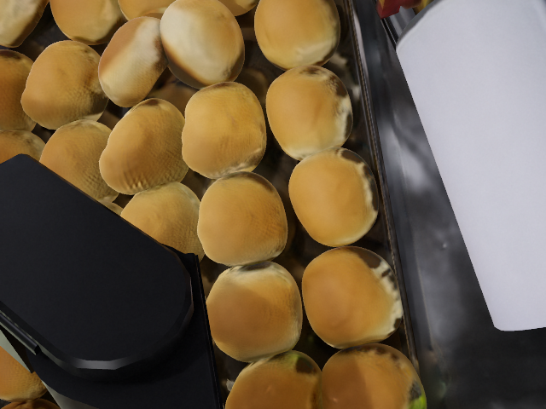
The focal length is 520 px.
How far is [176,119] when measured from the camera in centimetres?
47.7

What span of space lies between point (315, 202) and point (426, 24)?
16.8 centimetres

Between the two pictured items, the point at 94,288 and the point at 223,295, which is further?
the point at 223,295

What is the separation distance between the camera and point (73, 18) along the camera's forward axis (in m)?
0.51

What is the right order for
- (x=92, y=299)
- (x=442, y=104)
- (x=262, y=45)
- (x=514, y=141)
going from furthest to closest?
(x=262, y=45) > (x=442, y=104) > (x=514, y=141) > (x=92, y=299)

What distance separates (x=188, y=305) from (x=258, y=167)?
0.801 ft

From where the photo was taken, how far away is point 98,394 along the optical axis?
0.25m

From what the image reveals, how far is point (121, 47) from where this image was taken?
0.46 m

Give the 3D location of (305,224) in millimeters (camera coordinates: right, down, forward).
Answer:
(28, 17, 447)

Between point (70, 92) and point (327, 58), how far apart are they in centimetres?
24.2

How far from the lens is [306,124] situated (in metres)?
0.45

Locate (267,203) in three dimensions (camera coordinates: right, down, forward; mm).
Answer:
(-5, -1, 445)

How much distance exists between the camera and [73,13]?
0.50 metres

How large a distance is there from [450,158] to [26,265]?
0.25 meters

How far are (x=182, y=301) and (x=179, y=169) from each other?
0.23 meters

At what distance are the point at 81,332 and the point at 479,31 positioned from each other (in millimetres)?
271

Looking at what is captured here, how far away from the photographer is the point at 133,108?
19.09 inches

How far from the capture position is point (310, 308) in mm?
426

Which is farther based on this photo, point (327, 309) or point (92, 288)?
point (327, 309)

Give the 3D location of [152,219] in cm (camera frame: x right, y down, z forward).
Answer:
(-10.2, 1.3, 43.7)

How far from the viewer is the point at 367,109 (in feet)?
1.58

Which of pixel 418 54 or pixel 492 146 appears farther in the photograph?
pixel 418 54

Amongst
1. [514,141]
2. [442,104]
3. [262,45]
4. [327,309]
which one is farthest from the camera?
[262,45]
